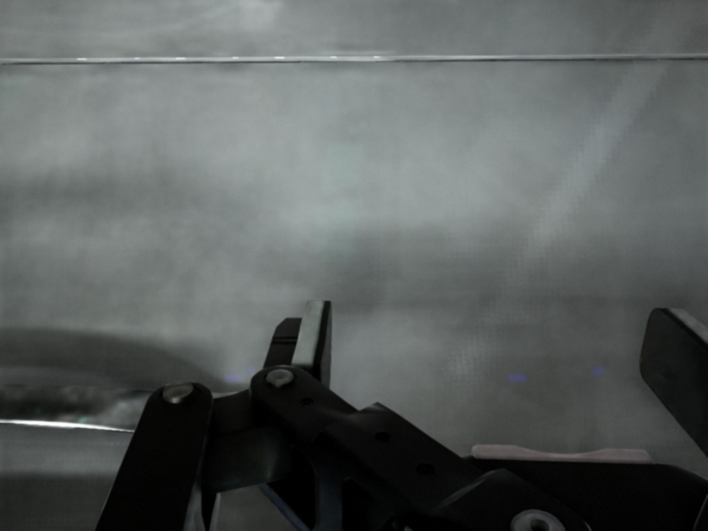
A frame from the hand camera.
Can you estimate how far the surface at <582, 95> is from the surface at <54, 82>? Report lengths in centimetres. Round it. ~22 centimeters.
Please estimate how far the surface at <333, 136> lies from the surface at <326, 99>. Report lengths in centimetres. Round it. ~2 centimeters.
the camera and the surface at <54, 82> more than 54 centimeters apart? No.
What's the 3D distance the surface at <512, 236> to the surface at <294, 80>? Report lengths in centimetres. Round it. ~11 centimeters.
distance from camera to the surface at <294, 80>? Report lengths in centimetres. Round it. ~24 centimeters.
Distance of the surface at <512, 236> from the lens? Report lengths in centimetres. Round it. ~21 centimeters.
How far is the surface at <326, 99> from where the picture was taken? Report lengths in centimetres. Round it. ~24 centimeters.
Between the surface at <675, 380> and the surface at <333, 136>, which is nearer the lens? The surface at <675, 380>.
